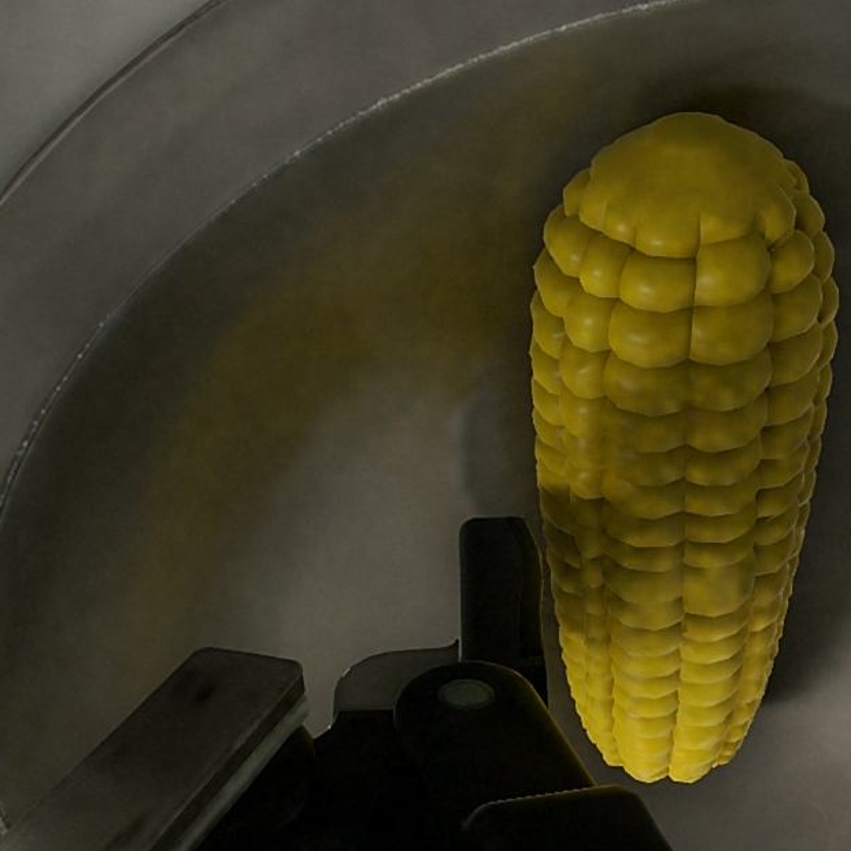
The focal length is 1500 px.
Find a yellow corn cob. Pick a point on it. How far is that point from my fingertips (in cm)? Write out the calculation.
Where the fingertips would meet: pixel (693, 581), depth ≈ 16.8 cm
Yellow corn cob: pixel (669, 284), depth ≈ 13.8 cm
Ahead = object depth - fingertip depth = 13.8 - 16.8 = -3.0 cm
Right of the fingertips ≈ -0.8 cm
Down from the fingertips ≈ -2.6 cm
Straight-line distance = √(ahead² + right² + down²) = √((-3.0)² + (-0.8)² + (-2.6)²) = 4.0 cm
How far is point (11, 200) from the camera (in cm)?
10.7
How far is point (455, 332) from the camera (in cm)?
17.6
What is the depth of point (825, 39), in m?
0.137
